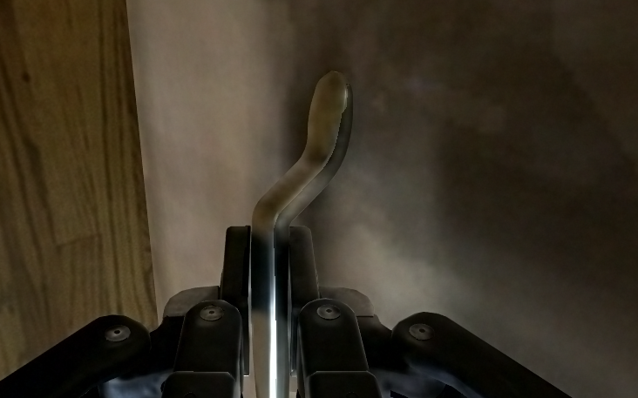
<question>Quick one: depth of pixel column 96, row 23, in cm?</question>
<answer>68.6 centimeters or so.</answer>
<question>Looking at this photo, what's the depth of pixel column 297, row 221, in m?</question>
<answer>0.183 meters.</answer>
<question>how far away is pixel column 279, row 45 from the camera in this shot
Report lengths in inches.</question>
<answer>It's 6.7 inches away.</answer>
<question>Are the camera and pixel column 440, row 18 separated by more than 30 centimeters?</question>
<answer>no</answer>
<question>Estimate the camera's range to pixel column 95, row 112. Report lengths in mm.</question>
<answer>718 millimeters or so.</answer>
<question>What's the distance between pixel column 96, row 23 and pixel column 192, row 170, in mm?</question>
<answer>Roughly 536 millimeters in a straight line.</answer>
